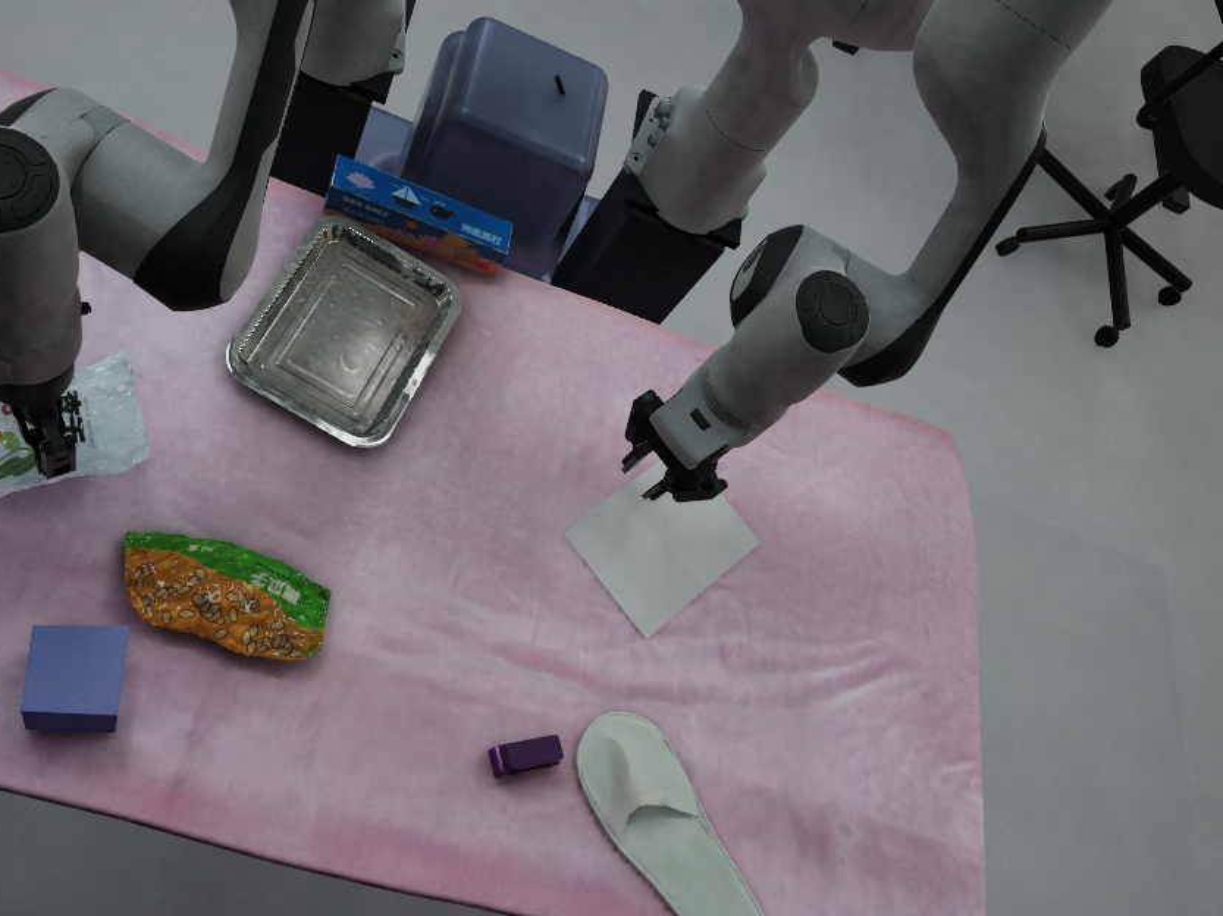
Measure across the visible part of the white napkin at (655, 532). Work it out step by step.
Physical span ≈ 14.9 cm
Edges: (620, 489), (703, 590)
Apparent span = √((703 - 620)² + (590 - 489)²) = 131 px
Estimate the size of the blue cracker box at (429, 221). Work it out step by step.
Physical span ≈ 21.5 cm
Edges: (328, 182), (507, 252)
Apparent span = √((507 - 328)² + (252 - 182)²) = 192 px
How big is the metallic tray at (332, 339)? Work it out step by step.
Physical span ≈ 19.1 cm
Edges: (270, 285), (423, 377)
Apparent span = √((423 - 270)² + (377 - 285)²) = 179 px
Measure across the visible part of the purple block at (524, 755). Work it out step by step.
Physical span ≈ 7.2 cm
Edges: (490, 763), (562, 748)
Apparent span = √((562 - 490)² + (763 - 748)²) = 74 px
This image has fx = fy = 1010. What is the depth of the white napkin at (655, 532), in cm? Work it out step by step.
Distance from the camera = focal length × physical span / apparent span = 1010 × 14.9 / 131 = 114.9 cm
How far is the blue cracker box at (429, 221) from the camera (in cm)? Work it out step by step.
Distance from the camera = focal length × physical span / apparent span = 1010 × 21.5 / 192 = 113.1 cm
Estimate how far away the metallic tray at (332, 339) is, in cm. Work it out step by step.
Distance from the camera = focal length × physical span / apparent span = 1010 × 19.1 / 179 = 107.8 cm
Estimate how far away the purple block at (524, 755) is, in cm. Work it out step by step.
Distance from the camera = focal length × physical span / apparent span = 1010 × 7.2 / 74 = 98.3 cm
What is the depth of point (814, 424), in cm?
130.6
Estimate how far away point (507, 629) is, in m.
1.060
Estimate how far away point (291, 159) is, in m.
1.353
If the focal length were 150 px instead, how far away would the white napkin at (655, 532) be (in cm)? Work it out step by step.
Distance from the camera = focal length × physical span / apparent span = 150 × 14.9 / 131 = 17.1 cm
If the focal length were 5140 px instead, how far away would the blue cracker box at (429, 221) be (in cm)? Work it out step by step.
Distance from the camera = focal length × physical span / apparent span = 5140 × 21.5 / 192 = 575.6 cm
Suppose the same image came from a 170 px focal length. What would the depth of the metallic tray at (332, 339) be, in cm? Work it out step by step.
Distance from the camera = focal length × physical span / apparent span = 170 × 19.1 / 179 = 18.1 cm
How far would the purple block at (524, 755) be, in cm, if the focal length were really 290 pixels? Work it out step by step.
Distance from the camera = focal length × physical span / apparent span = 290 × 7.2 / 74 = 28.2 cm
